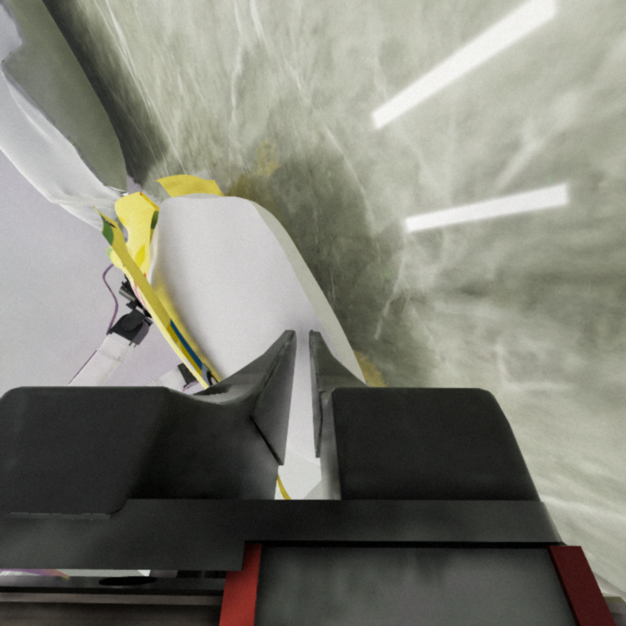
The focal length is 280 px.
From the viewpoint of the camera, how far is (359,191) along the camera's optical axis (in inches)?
5.39

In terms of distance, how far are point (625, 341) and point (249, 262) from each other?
0.148 meters

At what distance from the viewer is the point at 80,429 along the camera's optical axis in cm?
3.1

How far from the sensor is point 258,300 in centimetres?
15.5

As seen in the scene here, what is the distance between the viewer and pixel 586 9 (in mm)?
60

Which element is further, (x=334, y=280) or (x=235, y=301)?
(x=334, y=280)

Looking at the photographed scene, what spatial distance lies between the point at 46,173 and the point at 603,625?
0.538 metres

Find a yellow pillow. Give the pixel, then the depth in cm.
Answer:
(129, 213), 26.7 cm

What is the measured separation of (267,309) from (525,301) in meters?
0.115

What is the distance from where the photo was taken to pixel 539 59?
69 millimetres

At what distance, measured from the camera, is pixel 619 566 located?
0.144 metres

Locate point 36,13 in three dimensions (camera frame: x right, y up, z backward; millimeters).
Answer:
(-309, 335, -317)

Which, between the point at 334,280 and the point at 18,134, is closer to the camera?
the point at 334,280

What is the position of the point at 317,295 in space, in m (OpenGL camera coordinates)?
(0.002, 0.010, -0.155)

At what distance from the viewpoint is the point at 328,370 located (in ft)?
0.301

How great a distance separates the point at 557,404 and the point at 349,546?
0.137 metres

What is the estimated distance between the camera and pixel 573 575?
24mm

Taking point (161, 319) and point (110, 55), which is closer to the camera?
point (161, 319)
